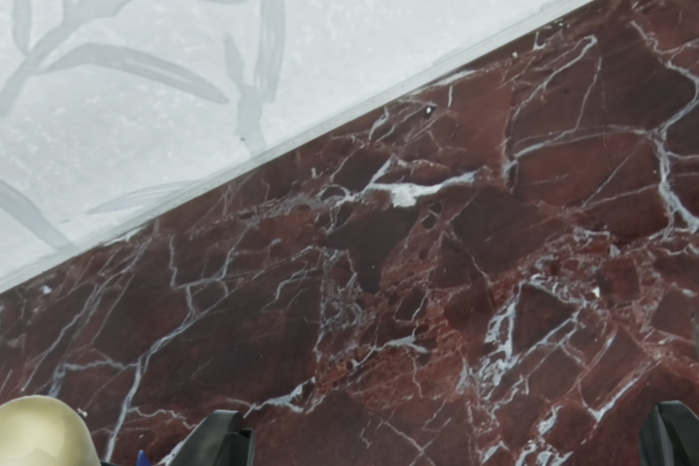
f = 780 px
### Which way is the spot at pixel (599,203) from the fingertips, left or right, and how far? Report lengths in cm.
right 10.7cm

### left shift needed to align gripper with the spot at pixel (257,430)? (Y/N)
Y

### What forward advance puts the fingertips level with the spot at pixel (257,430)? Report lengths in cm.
about 24.2cm

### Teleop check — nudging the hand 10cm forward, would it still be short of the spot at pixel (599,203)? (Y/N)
Y

